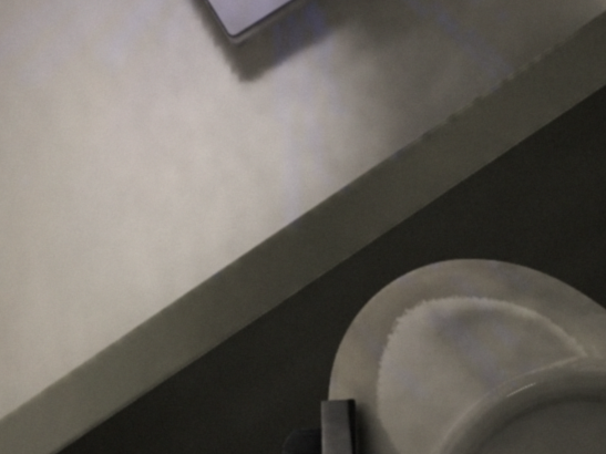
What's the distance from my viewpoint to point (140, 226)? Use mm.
337 mm
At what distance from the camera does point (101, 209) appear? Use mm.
338 mm
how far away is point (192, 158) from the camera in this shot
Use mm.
337 mm
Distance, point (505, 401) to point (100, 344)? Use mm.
246 mm
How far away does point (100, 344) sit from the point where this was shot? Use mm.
336 mm
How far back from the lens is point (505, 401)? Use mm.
116 mm
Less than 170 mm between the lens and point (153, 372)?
no
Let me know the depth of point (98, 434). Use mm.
384 mm
